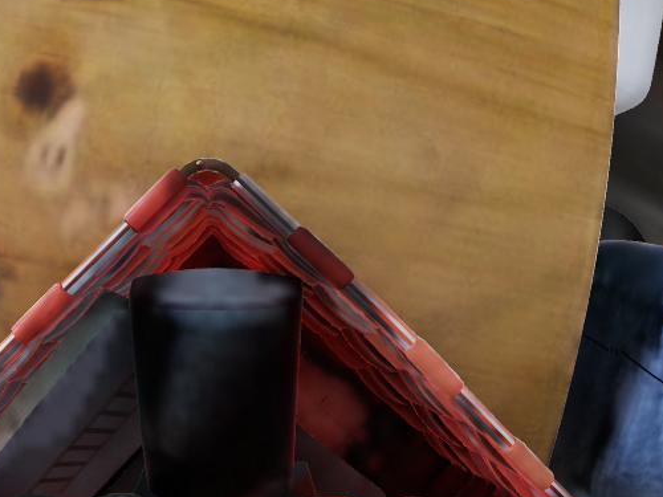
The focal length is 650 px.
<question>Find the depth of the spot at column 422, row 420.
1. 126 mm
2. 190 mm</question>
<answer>2</answer>
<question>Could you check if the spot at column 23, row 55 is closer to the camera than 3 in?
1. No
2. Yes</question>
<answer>1</answer>
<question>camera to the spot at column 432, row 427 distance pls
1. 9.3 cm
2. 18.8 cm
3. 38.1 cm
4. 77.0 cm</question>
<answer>2</answer>
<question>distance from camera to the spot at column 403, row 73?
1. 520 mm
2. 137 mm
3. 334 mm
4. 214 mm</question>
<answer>4</answer>
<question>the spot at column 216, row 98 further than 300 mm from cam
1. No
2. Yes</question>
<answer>1</answer>
